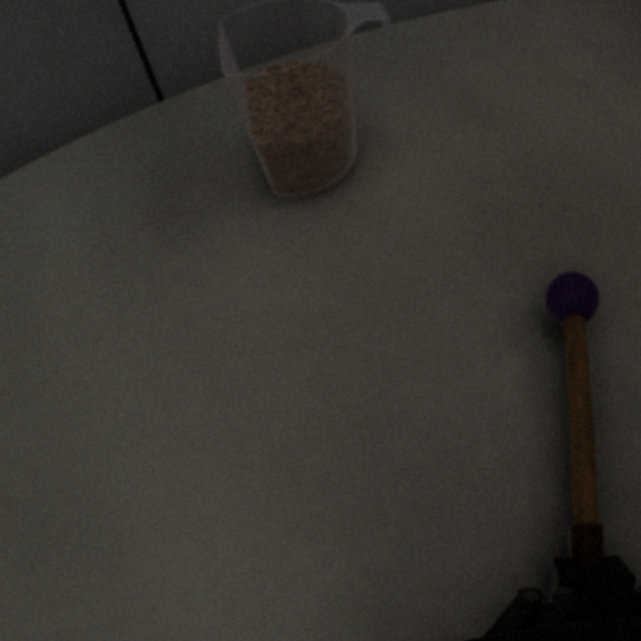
**I need to know which of pixel (3, 137) and pixel (454, 558) is farther from the camera.**
pixel (3, 137)

**From the camera, how far is pixel (66, 475), in inches? Digits only.**
9.2

**Work out how far the mallet @ (582, 294) is from the camera's viewpoint. Give it in inches. Digits only.**
8.0

